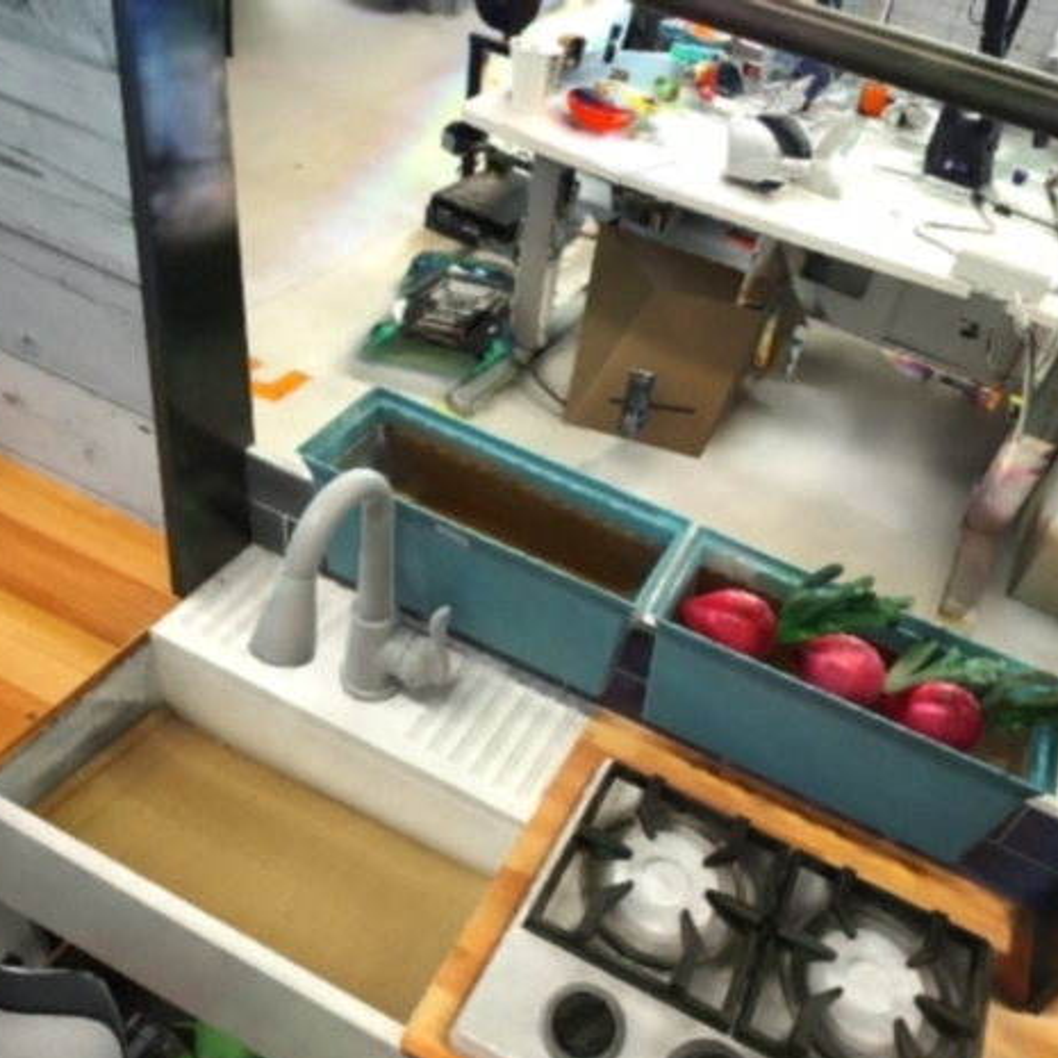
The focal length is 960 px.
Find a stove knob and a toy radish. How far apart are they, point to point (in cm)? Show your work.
Stove knob: pixel (581, 1036), depth ≈ 53.6 cm
Toy radish: pixel (956, 706), depth ≈ 58.8 cm
Difference in the image plane ≈ 28.9 cm
Depth difference = 58.8 - 53.6 = 5.2 cm
Distance = √(difference in the image plane² + depth difference²) = √(28.9² + 5.2²) = 29.4 cm
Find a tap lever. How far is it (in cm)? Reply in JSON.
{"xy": [419, 667], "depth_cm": 67.4}
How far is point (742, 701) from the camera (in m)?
0.624
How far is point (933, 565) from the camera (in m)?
1.895
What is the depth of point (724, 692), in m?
0.626
